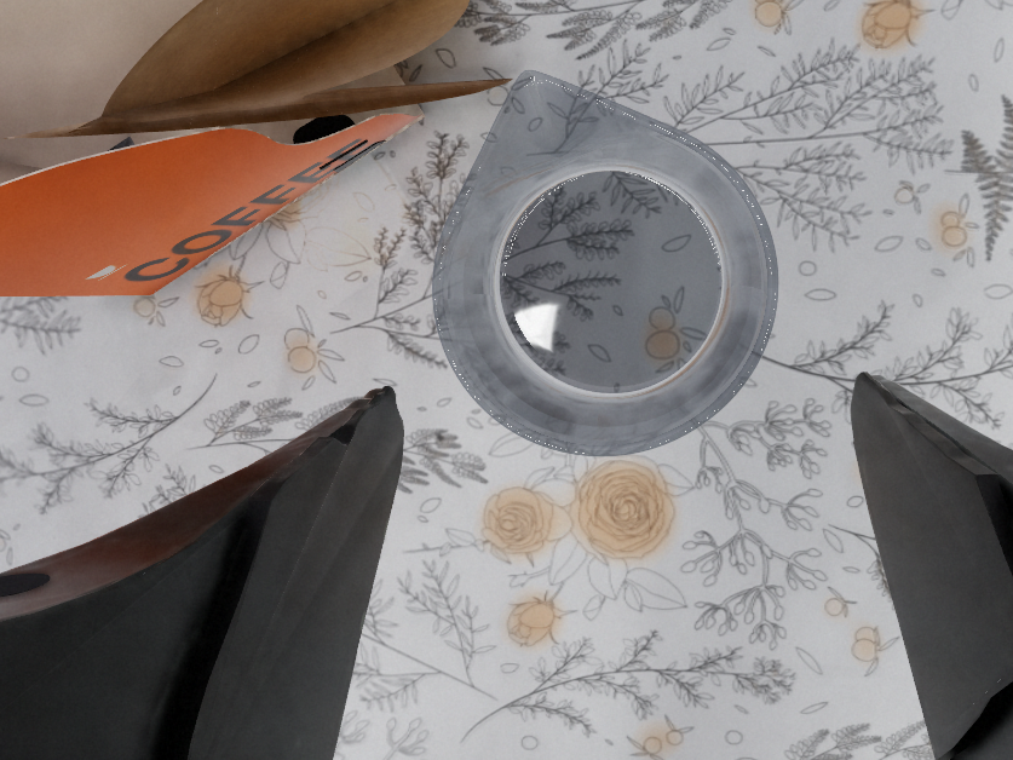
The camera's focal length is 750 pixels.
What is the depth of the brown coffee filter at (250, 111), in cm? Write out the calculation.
True size ≈ 13.9 cm
Opposite edges: (27, 137), (506, 82)
Size in pixels = √((506 − 27)² + (137 − 82)²) = 482 px
Distance = focal length × true size / size in pixels = 750 × 13.9 / 482 = 21.6 cm
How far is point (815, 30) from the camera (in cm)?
28.2
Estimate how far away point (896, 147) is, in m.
0.284
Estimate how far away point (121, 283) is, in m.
0.261
